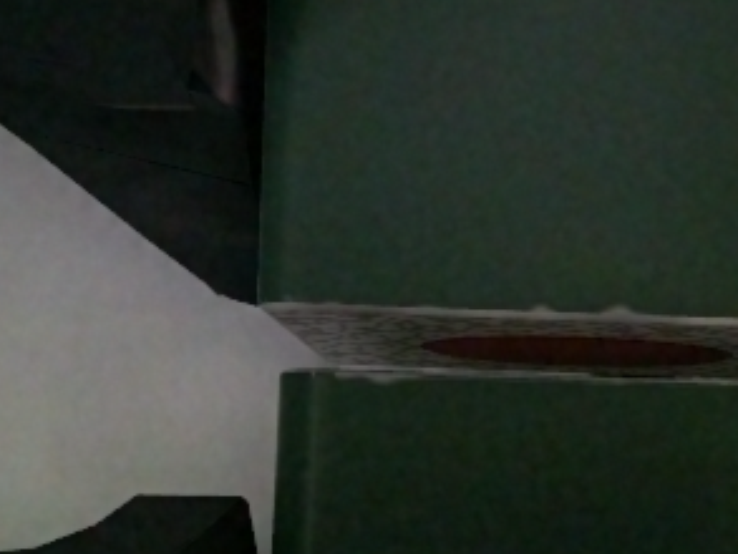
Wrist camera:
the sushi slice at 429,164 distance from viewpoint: 8.4 centimeters.
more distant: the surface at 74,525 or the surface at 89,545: The surface at 74,525.
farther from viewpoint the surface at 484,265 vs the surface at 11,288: The surface at 11,288.
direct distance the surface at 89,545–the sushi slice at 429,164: 2.6 centimeters.
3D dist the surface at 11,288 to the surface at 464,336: 4.4 centimeters.
